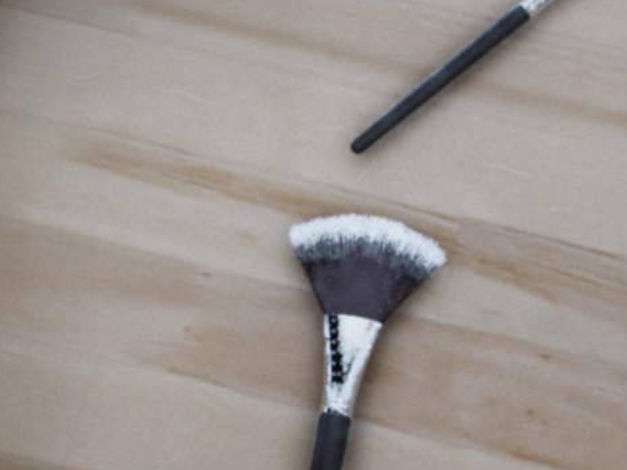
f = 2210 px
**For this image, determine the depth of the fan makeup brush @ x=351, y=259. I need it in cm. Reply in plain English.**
Its depth is about 78.9 cm.

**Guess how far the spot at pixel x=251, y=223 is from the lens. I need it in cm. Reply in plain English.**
The depth is 80.5 cm.

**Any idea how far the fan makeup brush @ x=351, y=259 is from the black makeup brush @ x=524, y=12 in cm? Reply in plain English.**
I get 12.5 cm.

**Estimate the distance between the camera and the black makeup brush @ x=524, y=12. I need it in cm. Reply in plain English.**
It's 83.8 cm away.

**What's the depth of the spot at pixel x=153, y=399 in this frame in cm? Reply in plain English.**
Somewhere near 77.2 cm.

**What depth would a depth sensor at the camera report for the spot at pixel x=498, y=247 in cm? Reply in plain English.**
I'd say 80.0 cm.

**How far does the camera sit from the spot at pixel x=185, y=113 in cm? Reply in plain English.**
About 82.7 cm from the camera.

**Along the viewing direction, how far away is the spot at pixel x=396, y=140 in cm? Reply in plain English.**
It's 82.1 cm away.

